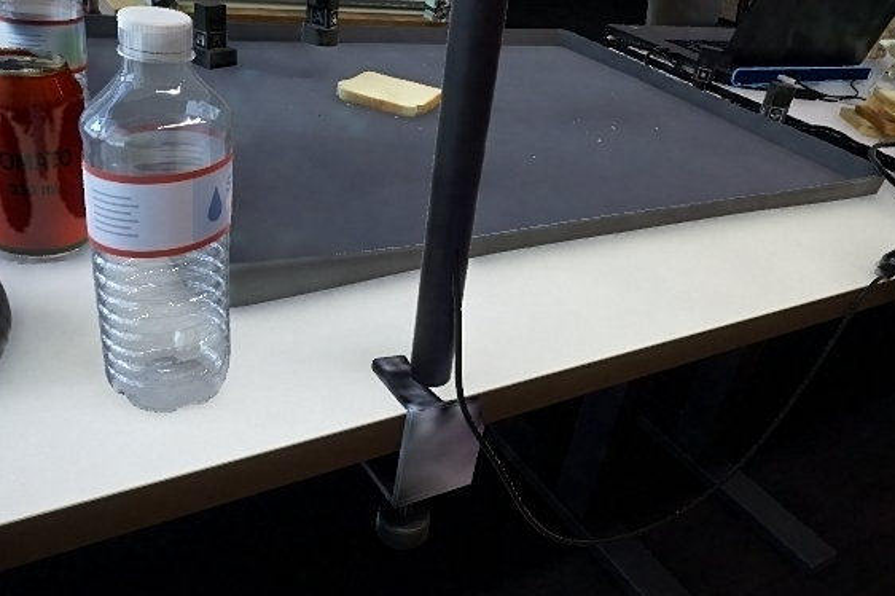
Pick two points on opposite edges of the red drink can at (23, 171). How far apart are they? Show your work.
Physical size ≈ 13.0 cm
Opposite edges: (19, 47), (26, 256)
Size in the image = √((26 - 19)² + (256 - 47)²) = 209 px
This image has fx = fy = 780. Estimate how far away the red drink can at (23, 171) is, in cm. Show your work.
Distance = focal length · physical size / size in the image = 780 · 13.0 / 209 = 48.5 cm
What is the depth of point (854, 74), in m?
1.402
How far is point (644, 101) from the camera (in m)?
1.101
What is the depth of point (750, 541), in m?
1.456
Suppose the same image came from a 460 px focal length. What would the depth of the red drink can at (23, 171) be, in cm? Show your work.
Distance = focal length · physical size / size in the image = 460 · 13.0 / 209 = 28.6 cm
